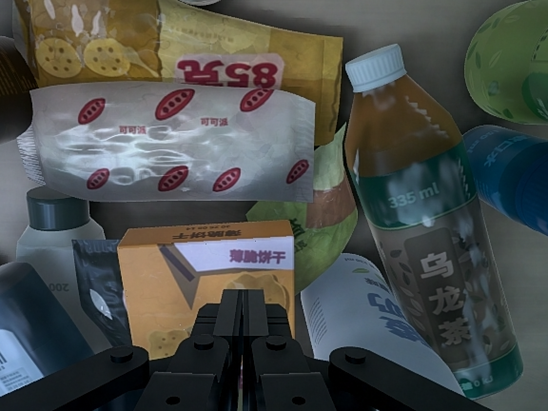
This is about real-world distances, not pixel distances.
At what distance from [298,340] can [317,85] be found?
18.2 cm

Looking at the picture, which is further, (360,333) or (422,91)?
(422,91)

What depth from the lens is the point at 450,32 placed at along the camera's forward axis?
0.276 metres

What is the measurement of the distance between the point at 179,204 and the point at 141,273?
67 millimetres

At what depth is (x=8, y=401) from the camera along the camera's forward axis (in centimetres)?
8.8

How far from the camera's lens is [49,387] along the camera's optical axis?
0.092m

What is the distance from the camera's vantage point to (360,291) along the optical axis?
0.261 m

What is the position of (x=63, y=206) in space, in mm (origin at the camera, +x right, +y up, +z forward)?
(-119, -1, 260)

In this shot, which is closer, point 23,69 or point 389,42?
point 23,69

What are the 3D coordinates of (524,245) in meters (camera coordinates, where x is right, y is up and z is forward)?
(0.173, -0.028, 0.323)

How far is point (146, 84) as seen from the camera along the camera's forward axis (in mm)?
239

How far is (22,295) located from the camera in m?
0.237

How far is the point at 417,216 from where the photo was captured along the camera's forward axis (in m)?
0.245

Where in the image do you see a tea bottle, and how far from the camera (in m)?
(420, 197), 0.241 m

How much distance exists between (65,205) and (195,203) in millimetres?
78

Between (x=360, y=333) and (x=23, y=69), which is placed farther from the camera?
(x=23, y=69)

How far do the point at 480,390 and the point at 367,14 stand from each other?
0.234 metres

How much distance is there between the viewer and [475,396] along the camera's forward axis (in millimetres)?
284

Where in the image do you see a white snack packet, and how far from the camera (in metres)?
(146, 135), 0.234 metres
